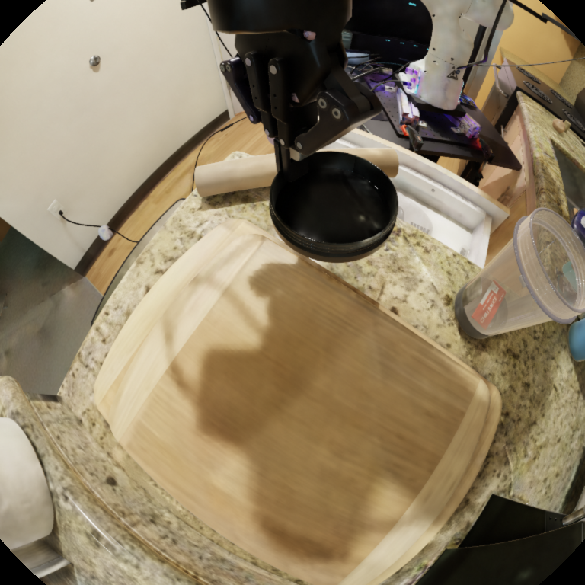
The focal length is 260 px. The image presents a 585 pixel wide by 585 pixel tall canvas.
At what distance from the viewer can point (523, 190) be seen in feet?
1.651

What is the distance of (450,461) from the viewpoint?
7.63 inches

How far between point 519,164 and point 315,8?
90.2 centimetres

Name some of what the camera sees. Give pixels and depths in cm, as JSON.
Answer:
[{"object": "wooden cutting board", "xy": [317, 443], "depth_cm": 21.2}, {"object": "clear plastic cup", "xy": [529, 290], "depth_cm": 14.5}, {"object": "brown cylinder", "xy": [235, 172], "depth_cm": 31.6}]

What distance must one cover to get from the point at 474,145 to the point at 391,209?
665mm

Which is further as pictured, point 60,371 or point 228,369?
point 60,371

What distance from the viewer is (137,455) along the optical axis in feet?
0.679

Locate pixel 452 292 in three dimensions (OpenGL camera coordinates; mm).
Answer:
(201, 0, -291)

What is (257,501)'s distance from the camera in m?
0.192

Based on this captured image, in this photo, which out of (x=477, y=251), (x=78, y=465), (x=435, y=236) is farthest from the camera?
(x=435, y=236)

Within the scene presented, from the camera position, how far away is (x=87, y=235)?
3.931ft

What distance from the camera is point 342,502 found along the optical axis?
189 millimetres

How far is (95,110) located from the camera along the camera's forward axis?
825 mm

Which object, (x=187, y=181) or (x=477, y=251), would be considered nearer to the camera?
(x=477, y=251)

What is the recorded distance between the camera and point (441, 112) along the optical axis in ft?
1.747

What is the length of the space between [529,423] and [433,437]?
0.186m

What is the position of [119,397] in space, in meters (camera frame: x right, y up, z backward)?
(-0.188, -0.115, -0.229)

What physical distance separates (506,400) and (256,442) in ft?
1.004
